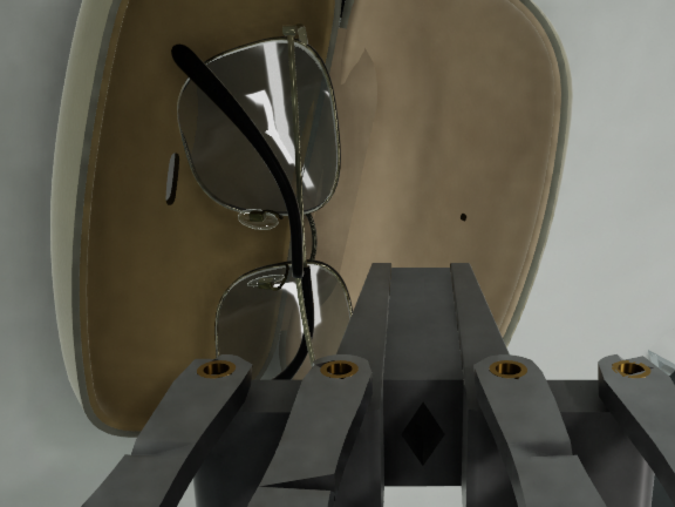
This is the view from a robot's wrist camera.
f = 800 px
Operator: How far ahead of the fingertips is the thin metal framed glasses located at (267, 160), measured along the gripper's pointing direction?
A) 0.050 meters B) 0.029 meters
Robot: A
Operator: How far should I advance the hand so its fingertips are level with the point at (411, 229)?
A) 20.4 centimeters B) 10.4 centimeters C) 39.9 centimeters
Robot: B
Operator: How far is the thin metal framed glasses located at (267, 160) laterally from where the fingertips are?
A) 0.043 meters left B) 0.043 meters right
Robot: A
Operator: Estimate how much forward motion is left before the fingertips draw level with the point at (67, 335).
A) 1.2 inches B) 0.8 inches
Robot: A
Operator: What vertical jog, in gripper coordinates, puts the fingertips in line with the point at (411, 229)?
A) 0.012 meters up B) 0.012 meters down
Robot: B
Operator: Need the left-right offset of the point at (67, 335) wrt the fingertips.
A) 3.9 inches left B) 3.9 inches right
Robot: A
